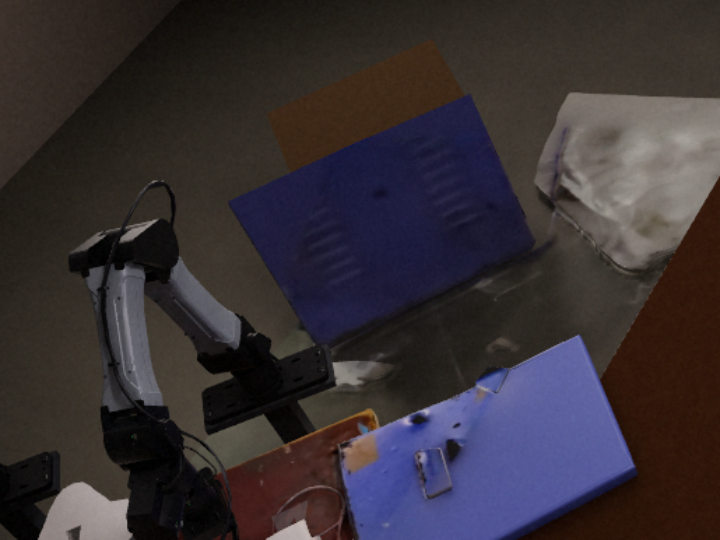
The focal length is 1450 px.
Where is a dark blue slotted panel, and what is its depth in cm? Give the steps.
Location: (380, 223)
Edges: (274, 278), (504, 172)
Span in pixels = sqrt((504 - 274)^2 + (278 - 172)^2) = 253 px
Real span: about 60.8 cm
Distance = focal length * real span / span in pixels = 1450 * 60.8 / 253 = 348.5 cm
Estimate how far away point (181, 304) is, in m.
1.94
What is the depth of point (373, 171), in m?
3.37
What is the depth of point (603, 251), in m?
3.56
